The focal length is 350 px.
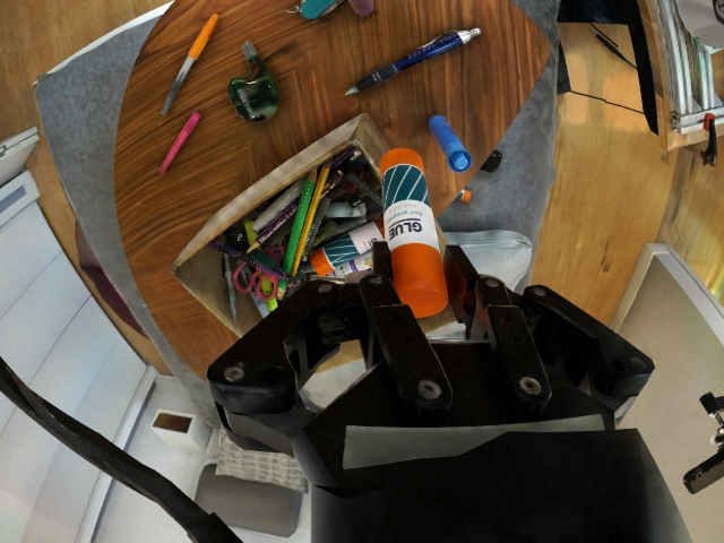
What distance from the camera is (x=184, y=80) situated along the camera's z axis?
0.299 meters

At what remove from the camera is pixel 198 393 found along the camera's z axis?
155.4cm

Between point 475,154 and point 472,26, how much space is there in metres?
0.133

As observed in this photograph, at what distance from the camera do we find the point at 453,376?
85 mm

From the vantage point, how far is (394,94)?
1.001 ft

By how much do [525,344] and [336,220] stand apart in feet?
1.045

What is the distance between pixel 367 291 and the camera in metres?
0.118

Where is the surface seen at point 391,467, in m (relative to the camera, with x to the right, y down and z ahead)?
(0.006, 0.039, 0.061)

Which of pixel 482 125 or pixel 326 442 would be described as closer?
pixel 326 442

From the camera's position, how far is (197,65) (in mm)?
289

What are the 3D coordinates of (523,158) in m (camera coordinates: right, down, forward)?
(0.402, -0.281, 0.774)

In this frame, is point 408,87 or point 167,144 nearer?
point 408,87

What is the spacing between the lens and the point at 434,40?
26.3 centimetres

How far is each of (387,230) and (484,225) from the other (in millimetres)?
782

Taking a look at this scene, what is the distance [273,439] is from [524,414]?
6.1 centimetres

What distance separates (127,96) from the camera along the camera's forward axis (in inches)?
12.02

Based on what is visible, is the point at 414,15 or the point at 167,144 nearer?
the point at 414,15

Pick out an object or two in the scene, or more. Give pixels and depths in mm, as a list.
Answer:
- green pencil [307,187]: 298 mm
- blue pen [453,41]: 257 mm
- orange glue stick [399,204]: 176 mm
- cardboard box [201,264]: 358 mm
